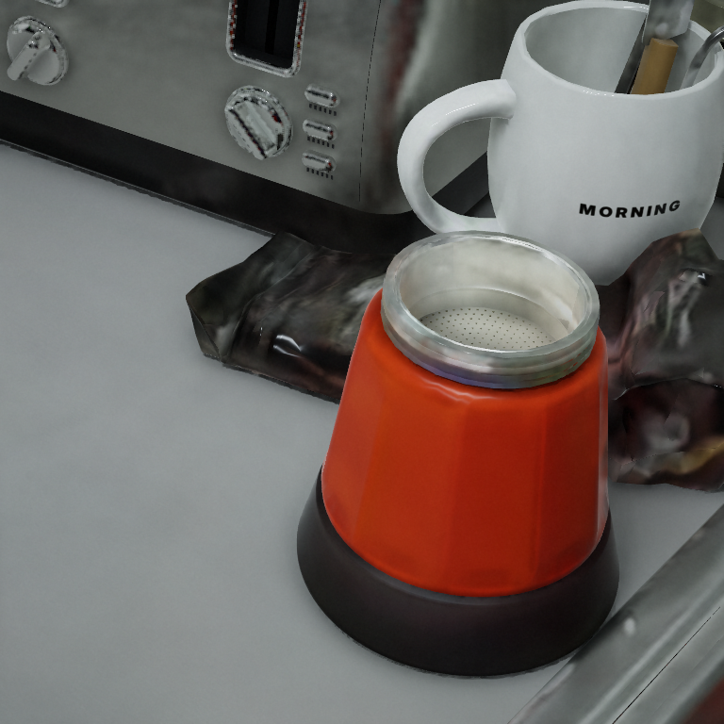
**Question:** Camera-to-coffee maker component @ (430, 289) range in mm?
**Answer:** The coffee maker component @ (430, 289) sits about 573 millimetres away.

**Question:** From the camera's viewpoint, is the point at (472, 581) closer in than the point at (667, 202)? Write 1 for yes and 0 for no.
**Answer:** 1

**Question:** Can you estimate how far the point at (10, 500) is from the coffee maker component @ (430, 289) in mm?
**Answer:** Straight line: 180 millimetres.

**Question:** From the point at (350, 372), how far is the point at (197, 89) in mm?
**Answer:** That's roughly 233 millimetres.

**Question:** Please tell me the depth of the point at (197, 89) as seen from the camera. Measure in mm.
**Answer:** Close to 744 millimetres.

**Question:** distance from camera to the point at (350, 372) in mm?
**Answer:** I'd say 559 millimetres.

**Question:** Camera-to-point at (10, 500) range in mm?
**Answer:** 628 millimetres from the camera.

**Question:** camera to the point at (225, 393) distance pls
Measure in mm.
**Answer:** I'd say 684 millimetres.

